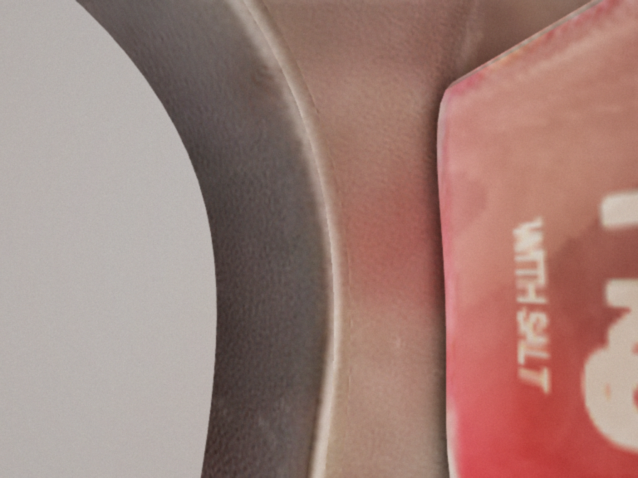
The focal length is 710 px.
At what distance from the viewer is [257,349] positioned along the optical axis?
0.17 metres

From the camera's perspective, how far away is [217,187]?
0.592 ft

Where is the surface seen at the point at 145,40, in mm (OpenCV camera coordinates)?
(-42, -48, 172)

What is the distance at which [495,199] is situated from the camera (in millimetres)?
147

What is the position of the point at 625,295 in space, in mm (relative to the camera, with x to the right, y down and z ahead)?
(50, 9, 115)

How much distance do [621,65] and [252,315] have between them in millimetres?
100

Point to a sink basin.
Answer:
(281, 369)

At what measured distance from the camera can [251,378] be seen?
17.1 centimetres

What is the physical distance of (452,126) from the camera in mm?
162

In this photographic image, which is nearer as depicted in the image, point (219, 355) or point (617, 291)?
point (617, 291)

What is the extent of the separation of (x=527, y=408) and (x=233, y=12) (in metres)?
0.10

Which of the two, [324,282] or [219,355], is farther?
[219,355]

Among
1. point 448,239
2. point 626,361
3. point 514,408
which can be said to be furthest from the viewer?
point 448,239

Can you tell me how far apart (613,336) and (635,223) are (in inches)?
0.76

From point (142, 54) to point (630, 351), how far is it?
130mm

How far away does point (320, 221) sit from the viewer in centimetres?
15.6

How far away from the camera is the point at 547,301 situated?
133mm

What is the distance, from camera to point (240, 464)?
0.17m
